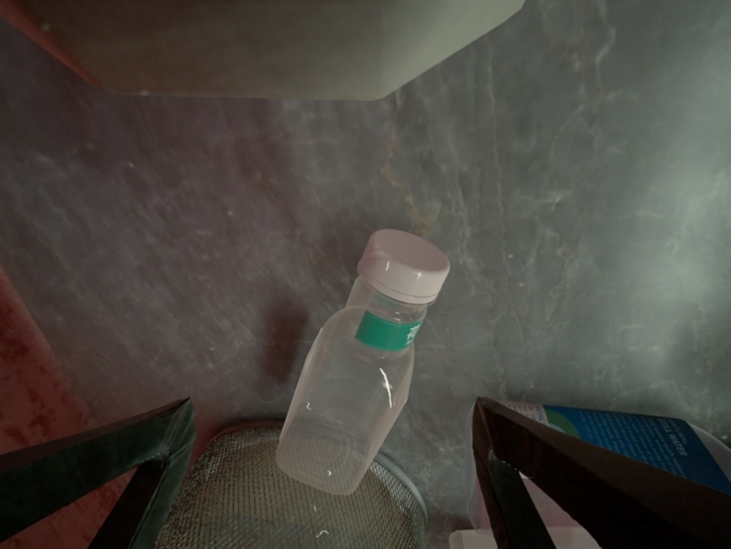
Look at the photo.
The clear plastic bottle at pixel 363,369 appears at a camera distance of 0.174 m.
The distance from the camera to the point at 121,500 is 0.081 m.
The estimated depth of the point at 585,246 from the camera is 0.178 m.
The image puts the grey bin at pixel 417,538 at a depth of 0.261 m.
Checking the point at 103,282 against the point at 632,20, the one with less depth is the point at 632,20.
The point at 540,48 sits 0.146 m from the camera.
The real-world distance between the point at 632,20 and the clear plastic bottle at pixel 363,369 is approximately 0.178 m.
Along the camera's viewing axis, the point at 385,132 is 0.172 m out.
